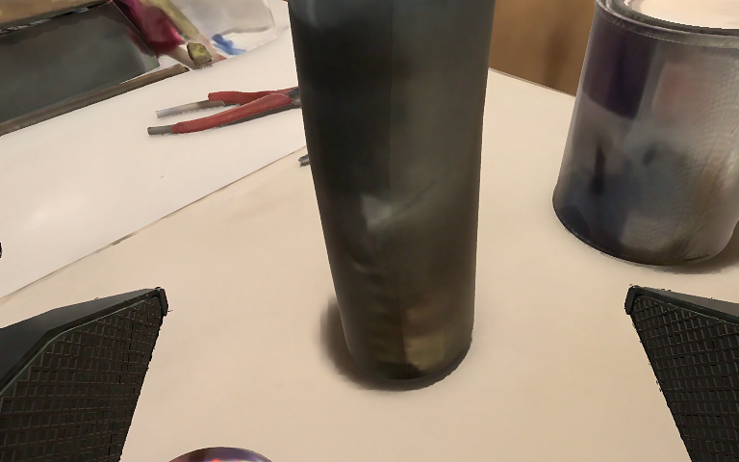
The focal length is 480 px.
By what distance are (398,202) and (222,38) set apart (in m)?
0.504

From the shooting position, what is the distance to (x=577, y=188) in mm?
295

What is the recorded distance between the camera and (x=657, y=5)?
255mm

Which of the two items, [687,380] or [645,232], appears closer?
[687,380]

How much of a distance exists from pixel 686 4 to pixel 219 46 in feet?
1.622

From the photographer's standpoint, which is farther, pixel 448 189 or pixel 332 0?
pixel 448 189

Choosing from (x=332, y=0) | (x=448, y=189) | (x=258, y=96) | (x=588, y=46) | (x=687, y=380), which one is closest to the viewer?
(x=687, y=380)

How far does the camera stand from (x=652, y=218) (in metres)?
0.267

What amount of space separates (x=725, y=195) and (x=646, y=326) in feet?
0.729

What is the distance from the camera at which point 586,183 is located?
0.286 m

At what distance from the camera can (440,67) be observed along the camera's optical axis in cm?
15.0

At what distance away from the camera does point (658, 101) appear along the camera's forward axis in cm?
23.1

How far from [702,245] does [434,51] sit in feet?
0.737

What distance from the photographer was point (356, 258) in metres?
0.194

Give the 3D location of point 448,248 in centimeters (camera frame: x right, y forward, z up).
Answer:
(3.2, 19.5, -0.7)

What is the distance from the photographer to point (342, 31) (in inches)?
5.68

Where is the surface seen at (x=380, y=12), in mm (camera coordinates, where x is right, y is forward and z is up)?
(3, 139, 63)
